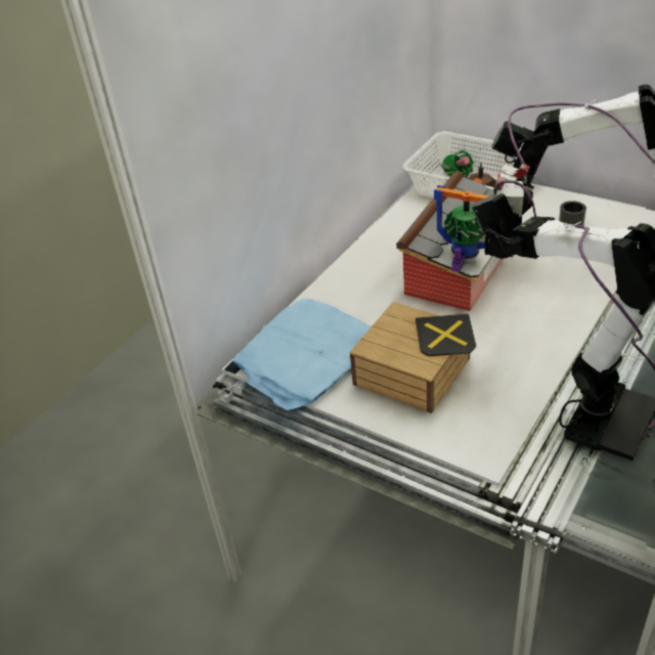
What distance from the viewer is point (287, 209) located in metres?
2.03

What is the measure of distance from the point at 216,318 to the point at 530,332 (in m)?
0.75

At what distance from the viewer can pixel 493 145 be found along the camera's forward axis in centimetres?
198.2

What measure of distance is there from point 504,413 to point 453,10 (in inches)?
49.50

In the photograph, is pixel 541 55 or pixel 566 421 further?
pixel 541 55

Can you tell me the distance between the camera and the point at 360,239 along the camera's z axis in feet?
7.55

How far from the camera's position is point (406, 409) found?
1775mm

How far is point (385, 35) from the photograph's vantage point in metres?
2.19

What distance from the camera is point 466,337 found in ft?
5.85

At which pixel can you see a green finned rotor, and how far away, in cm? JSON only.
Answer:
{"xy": [469, 233], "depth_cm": 190.8}

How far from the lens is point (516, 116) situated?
2.43 m

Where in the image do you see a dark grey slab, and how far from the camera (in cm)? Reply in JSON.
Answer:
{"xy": [431, 341], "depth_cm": 178.3}

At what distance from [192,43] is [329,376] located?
764mm

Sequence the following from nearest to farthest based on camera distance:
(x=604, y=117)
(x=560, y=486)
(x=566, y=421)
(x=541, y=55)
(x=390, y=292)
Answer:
(x=560, y=486) → (x=566, y=421) → (x=604, y=117) → (x=390, y=292) → (x=541, y=55)

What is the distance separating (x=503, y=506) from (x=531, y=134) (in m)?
0.90

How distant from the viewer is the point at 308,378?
184.5 centimetres

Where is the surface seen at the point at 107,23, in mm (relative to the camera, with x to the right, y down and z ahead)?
(-376, -522, 1388)

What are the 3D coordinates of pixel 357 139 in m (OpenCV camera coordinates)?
(0.083, -0.516, 2.229)

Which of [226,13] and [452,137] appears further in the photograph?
[452,137]

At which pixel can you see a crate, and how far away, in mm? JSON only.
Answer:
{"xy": [401, 361], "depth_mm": 1747}
